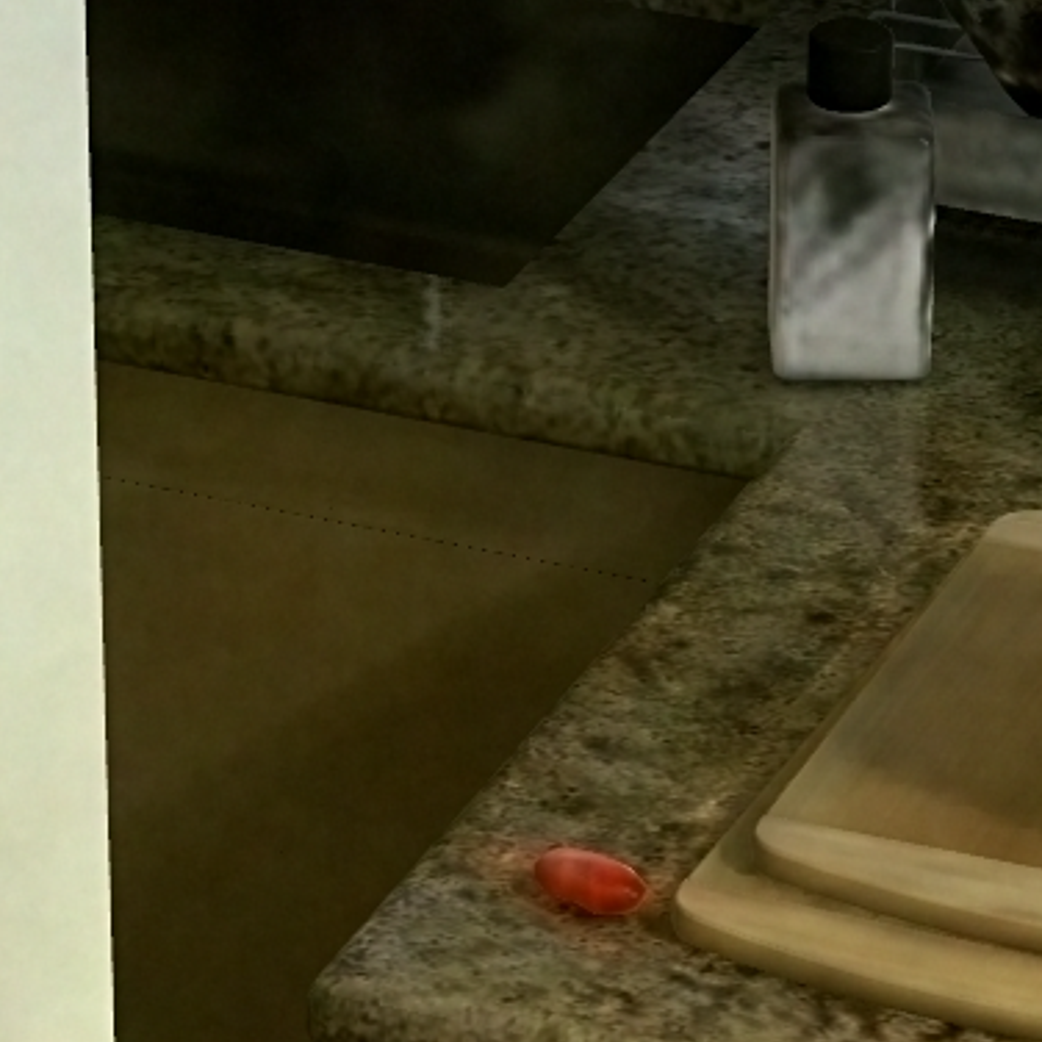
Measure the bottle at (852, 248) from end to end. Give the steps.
Real size ≈ 13.6 cm
Edge pixels: (852, 113), (852, 378)
Size in pixels = 378 − 113 = 265 px
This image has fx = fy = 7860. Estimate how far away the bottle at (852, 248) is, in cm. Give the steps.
Depth = focal length × real size / size in pixels = 7860 × 13.6 / 265 = 403.4 cm
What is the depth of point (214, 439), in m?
3.968
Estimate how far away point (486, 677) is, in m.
3.976
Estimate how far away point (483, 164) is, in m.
4.394
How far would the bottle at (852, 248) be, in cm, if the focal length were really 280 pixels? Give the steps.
Depth = focal length × real size / size in pixels = 280 × 13.6 / 265 = 14.4 cm
